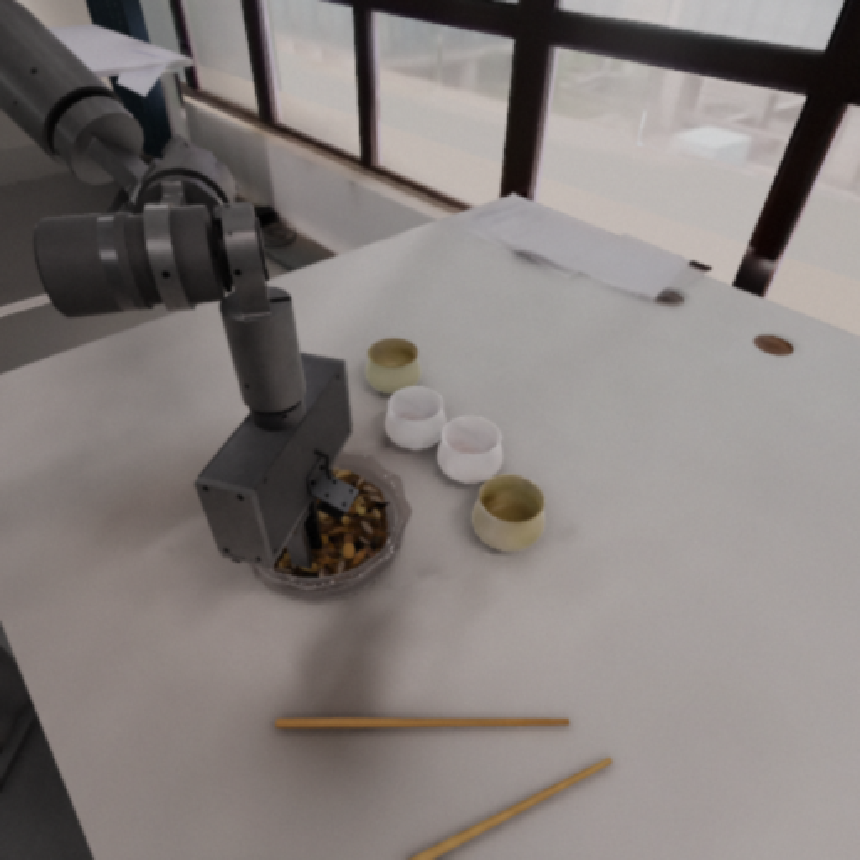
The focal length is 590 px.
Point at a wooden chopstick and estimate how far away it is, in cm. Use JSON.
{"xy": [316, 724], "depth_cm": 48.7}
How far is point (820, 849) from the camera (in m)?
0.43
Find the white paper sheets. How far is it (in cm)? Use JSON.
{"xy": [642, 262], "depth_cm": 114.3}
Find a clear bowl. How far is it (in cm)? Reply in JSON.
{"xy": [308, 592], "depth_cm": 56.3}
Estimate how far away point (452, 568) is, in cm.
61.2
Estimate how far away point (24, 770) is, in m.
0.76
